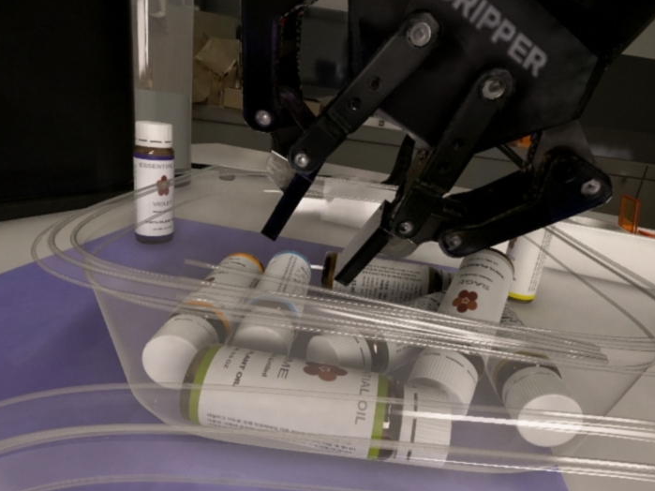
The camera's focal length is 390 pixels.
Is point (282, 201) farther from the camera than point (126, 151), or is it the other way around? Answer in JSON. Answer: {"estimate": "point (126, 151)"}
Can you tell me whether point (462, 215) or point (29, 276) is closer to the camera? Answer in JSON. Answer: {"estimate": "point (462, 215)"}
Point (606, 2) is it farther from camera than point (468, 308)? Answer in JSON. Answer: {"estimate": false}
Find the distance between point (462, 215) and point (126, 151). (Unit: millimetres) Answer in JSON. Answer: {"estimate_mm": 321}
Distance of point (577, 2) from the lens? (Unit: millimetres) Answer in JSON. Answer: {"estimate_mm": 80}
